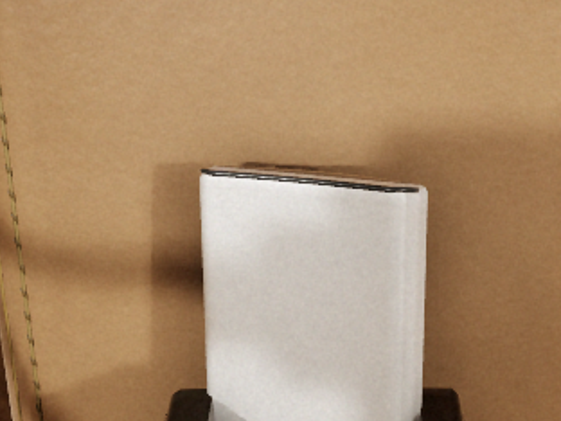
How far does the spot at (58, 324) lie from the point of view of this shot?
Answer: The camera is 170 mm from the spot at (58, 324).
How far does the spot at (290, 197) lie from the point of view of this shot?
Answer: The camera is 140 mm from the spot at (290, 197).
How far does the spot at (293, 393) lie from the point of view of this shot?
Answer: The camera is 149 mm from the spot at (293, 393).
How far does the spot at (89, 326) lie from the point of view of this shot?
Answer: The camera is 169 mm from the spot at (89, 326).
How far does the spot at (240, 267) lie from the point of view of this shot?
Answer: The camera is 145 mm from the spot at (240, 267).
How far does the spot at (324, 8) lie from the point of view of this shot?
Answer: The camera is 145 mm from the spot at (324, 8).
